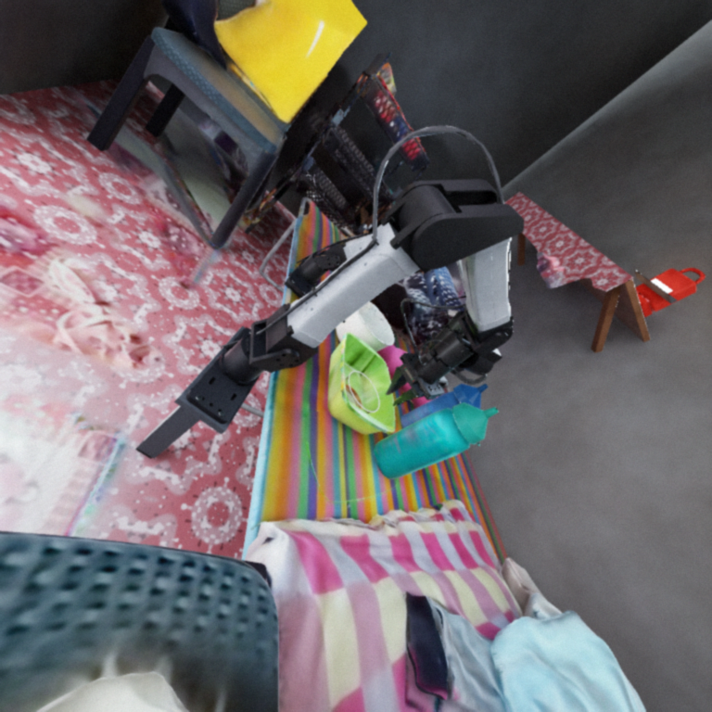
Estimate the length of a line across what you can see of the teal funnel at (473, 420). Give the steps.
True size: about 7.2 cm
Edge pixels: (470, 442), (475, 407)
Size in pixels = sqrt((475 - 470)^2 + (442 - 407)^2) = 35 px
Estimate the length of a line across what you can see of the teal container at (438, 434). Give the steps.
True size: about 9.2 cm
Edge pixels: (409, 425), (429, 465)
Size in pixels = sqrt((429 - 409)^2 + (465 - 425)^2) = 45 px
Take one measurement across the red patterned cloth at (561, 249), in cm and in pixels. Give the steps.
True size: about 18.7 cm
Edge pixels: (541, 276), (574, 232)
Size in pixels = sqrt((574 - 541)^2 + (276 - 232)^2) = 55 px
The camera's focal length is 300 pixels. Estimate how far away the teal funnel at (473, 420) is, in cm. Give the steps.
Depth = focal length * true size / size in pixels = 300 * 7.2 / 35 = 61.7 cm
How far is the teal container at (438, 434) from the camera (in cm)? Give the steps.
Depth = focal length * true size / size in pixels = 300 * 9.2 / 45 = 61.3 cm
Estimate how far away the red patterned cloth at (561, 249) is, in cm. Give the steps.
Depth = focal length * true size / size in pixels = 300 * 18.7 / 55 = 102.0 cm
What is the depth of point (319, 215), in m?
1.347
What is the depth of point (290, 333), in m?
0.430
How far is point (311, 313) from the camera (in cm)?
41.9
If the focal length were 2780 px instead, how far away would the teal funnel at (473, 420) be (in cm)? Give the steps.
Depth = focal length * true size / size in pixels = 2780 * 7.2 / 35 = 571.9 cm
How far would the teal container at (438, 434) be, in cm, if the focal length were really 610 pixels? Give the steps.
Depth = focal length * true size / size in pixels = 610 * 9.2 / 45 = 124.7 cm
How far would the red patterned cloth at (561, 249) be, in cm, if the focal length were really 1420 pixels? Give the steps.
Depth = focal length * true size / size in pixels = 1420 * 18.7 / 55 = 482.8 cm
